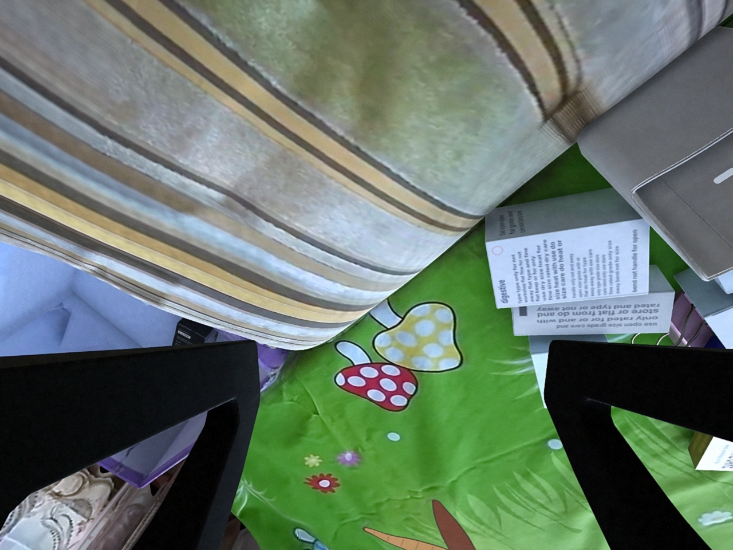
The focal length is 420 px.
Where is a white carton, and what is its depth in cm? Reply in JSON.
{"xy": [572, 243], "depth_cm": 18.4}
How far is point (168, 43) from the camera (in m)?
0.124
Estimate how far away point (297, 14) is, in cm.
11.8
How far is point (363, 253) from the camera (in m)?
0.189
